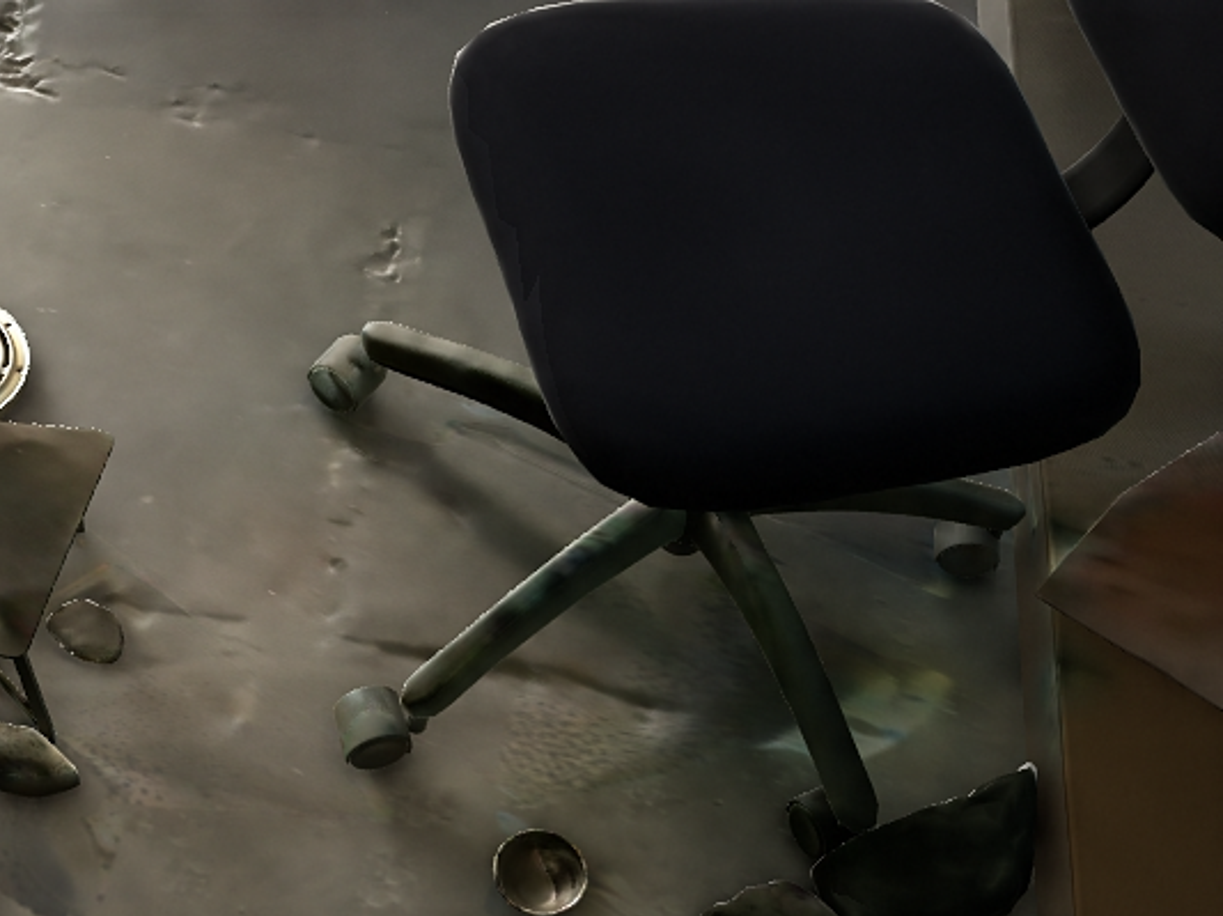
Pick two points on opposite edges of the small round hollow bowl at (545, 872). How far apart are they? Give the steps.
Real size: about 7.5 cm
Edges: (493, 872), (587, 872)
Size in pixels = 587 - 493 = 94 px
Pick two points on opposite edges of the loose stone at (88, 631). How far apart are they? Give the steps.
Real size: about 4.8 cm
Edges: (69, 651), (109, 611)
Size in pixels = sqrt((109 - 69)^2 + (651 - 611)^2) = 57 px
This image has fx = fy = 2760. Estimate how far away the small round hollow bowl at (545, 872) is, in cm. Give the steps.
Distance from the camera = focal length * real size / size in pixels = 2760 * 7.5 / 94 = 220.2 cm
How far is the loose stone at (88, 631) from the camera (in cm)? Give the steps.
Distance from the camera = focal length * real size / size in pixels = 2760 * 4.8 / 57 = 232.4 cm
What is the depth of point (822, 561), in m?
2.42
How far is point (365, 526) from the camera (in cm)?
237.2
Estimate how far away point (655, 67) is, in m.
2.06
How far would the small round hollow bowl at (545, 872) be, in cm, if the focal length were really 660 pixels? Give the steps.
Distance from the camera = focal length * real size / size in pixels = 660 * 7.5 / 94 = 52.7 cm
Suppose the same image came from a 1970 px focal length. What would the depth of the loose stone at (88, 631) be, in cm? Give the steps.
Distance from the camera = focal length * real size / size in pixels = 1970 * 4.8 / 57 = 165.9 cm
